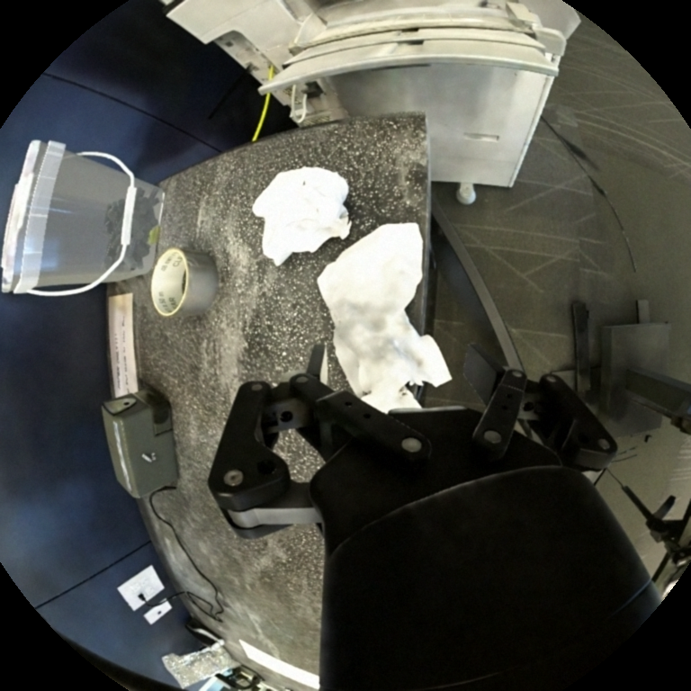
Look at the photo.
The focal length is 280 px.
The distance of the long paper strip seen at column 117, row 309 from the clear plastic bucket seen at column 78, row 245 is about 0.234 m.
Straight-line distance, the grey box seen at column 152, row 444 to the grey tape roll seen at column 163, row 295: 0.229 m.
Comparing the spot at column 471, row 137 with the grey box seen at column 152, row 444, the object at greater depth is the spot at column 471, row 137.
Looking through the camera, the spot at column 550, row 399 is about 0.108 m away.
